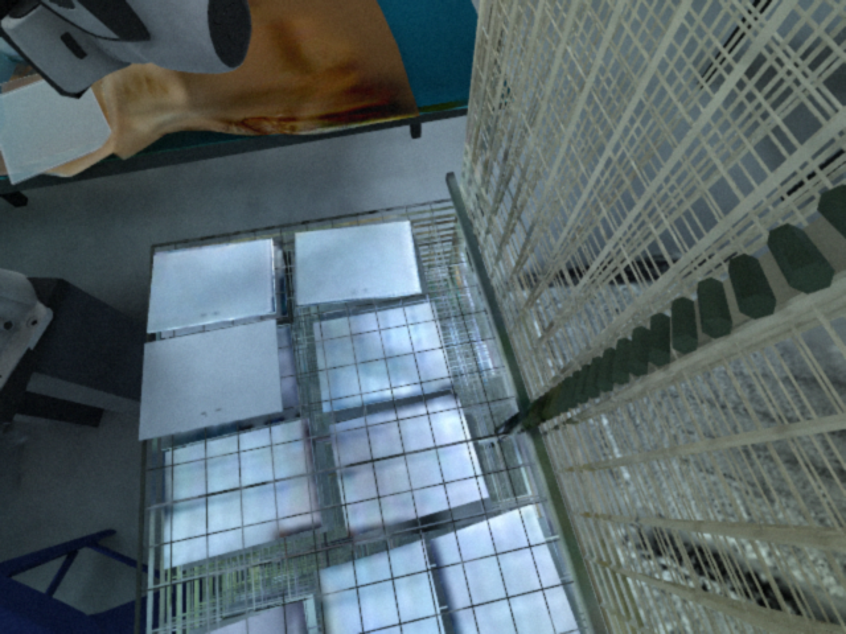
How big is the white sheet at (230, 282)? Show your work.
Physical size ≈ 23.5 cm
Endpoints: (150, 292), (274, 277)
Size in pixels = √((274 - 150)² + (292 - 277)²) = 125 px
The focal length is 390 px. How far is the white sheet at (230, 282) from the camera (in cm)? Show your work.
Distance = focal length · physical size / size in pixels = 390 · 23.5 / 125 = 73.3 cm
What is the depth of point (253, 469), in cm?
66.3
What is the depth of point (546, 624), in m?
0.58
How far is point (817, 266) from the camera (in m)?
0.15
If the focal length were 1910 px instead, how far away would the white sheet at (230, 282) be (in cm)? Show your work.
Distance = focal length · physical size / size in pixels = 1910 · 23.5 / 125 = 359.1 cm
